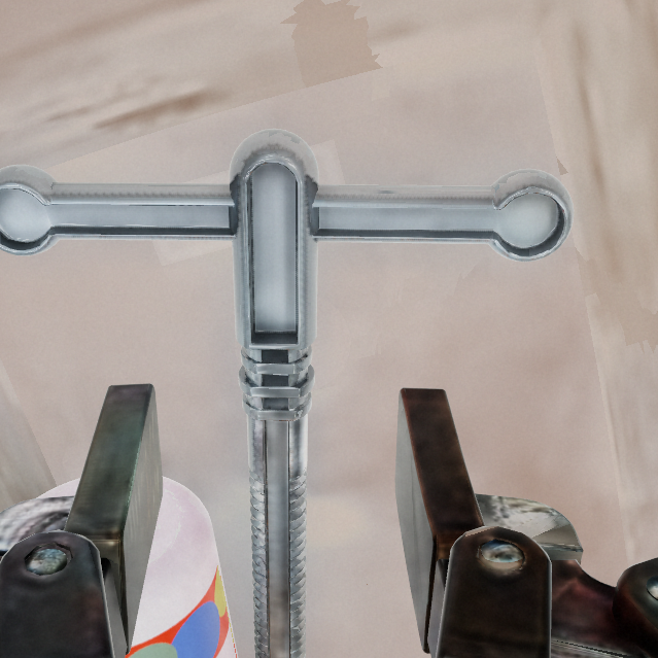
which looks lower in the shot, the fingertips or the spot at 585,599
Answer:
the spot at 585,599
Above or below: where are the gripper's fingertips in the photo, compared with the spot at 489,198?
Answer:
below
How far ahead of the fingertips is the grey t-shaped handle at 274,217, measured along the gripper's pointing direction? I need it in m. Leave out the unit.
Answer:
0.048
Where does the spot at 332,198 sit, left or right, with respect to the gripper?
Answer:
right
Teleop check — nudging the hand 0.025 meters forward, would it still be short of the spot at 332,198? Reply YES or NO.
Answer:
YES
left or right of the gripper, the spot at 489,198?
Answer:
right
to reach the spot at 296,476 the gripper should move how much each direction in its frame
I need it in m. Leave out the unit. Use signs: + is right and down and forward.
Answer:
[0.004, 0.042, 0.045]
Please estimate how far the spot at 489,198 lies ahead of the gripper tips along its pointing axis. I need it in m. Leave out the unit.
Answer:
0.045
